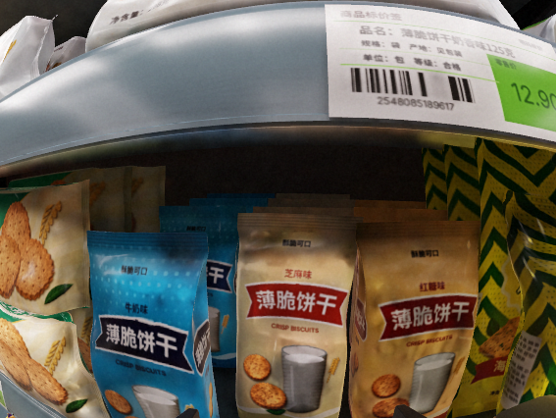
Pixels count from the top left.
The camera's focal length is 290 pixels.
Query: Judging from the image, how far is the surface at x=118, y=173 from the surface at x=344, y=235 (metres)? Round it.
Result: 0.20 m
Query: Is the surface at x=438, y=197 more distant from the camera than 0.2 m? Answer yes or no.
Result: yes
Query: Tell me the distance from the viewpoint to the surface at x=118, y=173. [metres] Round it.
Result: 0.23 m
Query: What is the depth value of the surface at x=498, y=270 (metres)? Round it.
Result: 0.15 m
